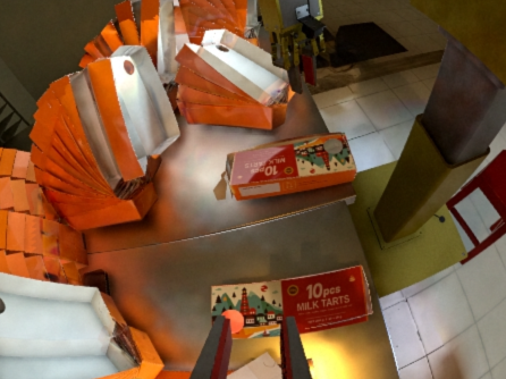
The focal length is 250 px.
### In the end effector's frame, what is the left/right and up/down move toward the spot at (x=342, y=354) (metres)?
Right 0.132 m, down 0.236 m

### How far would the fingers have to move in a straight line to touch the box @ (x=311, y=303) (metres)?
0.260 m

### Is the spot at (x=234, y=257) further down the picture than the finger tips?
No

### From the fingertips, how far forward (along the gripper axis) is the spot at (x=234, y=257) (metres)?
0.328 m

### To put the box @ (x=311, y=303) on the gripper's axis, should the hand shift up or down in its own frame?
Down

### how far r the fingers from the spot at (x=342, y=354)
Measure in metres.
0.328 m

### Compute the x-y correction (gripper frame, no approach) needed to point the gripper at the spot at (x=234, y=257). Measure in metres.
Left 0.055 m, down 0.104 m

